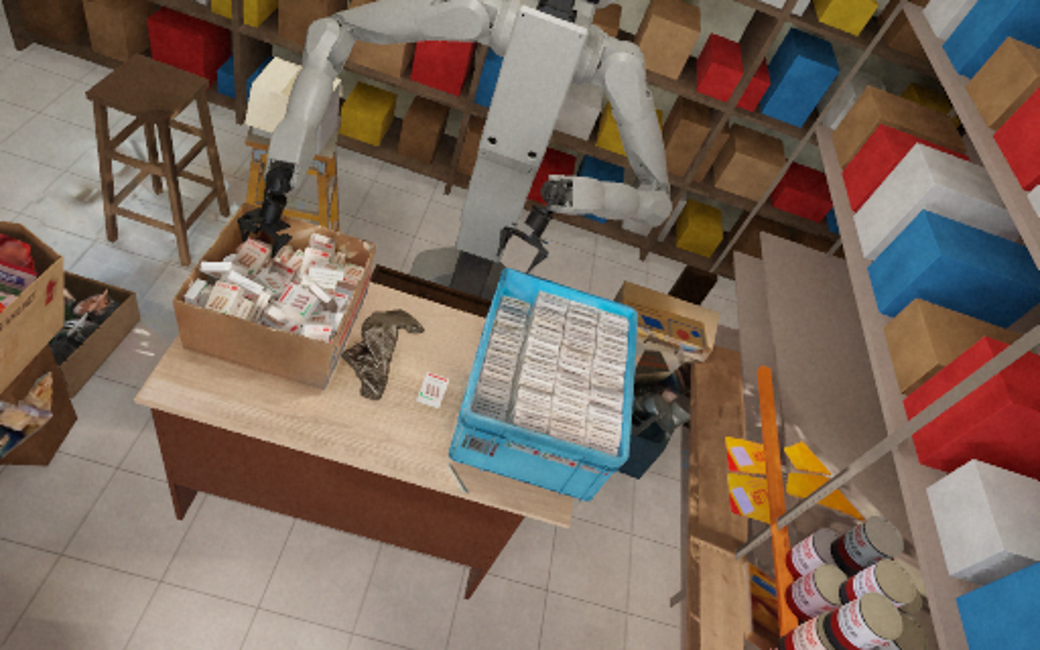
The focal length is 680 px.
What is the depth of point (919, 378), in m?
1.739
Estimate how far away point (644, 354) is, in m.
2.795
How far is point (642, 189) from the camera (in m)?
2.052
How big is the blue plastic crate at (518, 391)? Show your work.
Actual size ≈ 58.6 cm
Edges: (528, 483), (585, 292)
Apparent size = √((585 - 528)² + (483 - 292)²) = 199 px
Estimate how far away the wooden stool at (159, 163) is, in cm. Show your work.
Actual size ≈ 68.0 cm
Edges: (143, 54), (169, 231)
Apparent size = √((169 - 143)² + (231 - 54)²) = 179 px
Distance from the camera = focal length × actual size / apparent size = 680 × 68.0 / 179 = 258.3 cm
